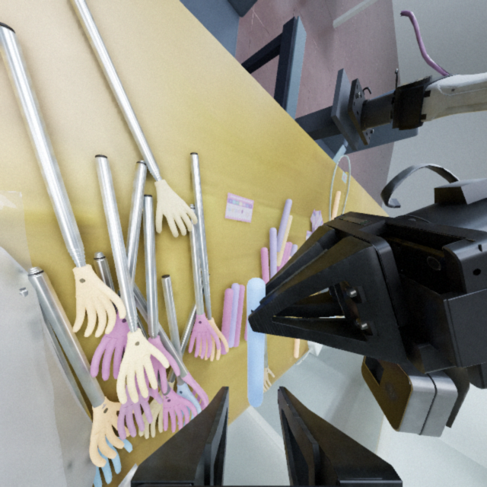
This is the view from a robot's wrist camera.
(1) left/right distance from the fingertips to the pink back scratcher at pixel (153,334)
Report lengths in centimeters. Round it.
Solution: 10 cm to the left
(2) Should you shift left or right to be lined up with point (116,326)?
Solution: Left
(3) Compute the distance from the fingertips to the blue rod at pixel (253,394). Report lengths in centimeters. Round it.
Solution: ~1 cm
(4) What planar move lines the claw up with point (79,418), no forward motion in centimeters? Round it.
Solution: 15 cm to the left, 5 cm down
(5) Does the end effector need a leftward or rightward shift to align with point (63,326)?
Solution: Left
